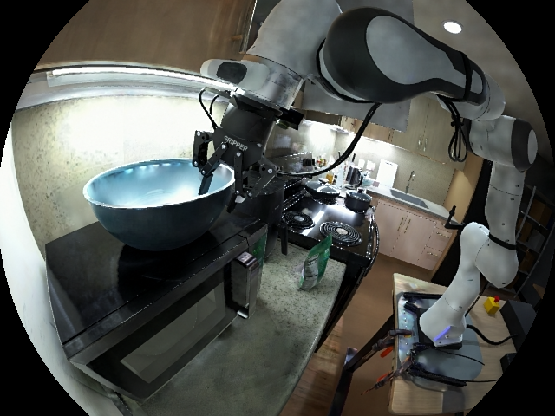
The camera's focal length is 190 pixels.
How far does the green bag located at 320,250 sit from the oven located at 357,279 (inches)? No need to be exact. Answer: Approximately 14 inches
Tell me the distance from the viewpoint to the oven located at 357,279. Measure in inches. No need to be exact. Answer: Approximately 31 inches
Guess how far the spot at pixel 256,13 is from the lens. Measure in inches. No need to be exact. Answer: Approximately 20 inches
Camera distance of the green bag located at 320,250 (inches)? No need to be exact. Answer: Approximately 24 inches
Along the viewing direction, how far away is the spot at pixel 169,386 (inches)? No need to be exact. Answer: Approximately 10 inches
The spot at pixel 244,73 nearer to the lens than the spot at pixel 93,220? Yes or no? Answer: Yes
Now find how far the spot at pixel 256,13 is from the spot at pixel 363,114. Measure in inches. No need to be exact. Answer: Approximately 24 inches
